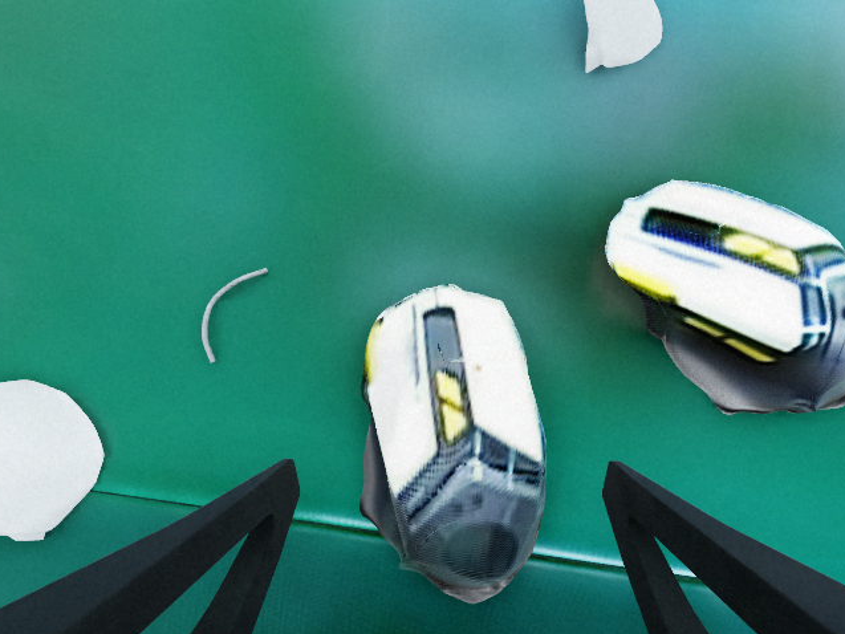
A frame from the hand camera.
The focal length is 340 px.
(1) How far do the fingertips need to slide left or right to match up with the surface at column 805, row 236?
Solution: Looks like 13.4 cm to the right.
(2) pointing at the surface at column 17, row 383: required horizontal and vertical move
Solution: 19.3 cm to the left and 0.2 cm up.
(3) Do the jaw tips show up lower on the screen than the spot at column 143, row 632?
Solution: No.
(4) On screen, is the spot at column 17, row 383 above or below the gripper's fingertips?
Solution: In the frame, the spot at column 17, row 383 is above the gripper's fingertips.
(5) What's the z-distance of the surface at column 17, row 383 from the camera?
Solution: About 15.0 cm from the camera.
